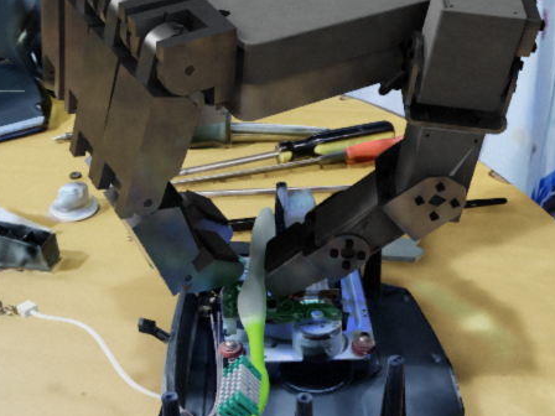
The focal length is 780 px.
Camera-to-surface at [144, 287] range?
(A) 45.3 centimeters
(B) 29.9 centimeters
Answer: A
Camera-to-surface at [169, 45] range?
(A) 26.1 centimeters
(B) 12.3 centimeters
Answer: A
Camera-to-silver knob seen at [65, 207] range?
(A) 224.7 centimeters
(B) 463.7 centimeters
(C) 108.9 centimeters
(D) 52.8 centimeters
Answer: D
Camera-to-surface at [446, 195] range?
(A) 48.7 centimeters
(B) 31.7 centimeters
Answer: B
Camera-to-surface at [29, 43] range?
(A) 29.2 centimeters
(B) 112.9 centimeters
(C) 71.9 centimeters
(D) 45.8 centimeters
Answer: C
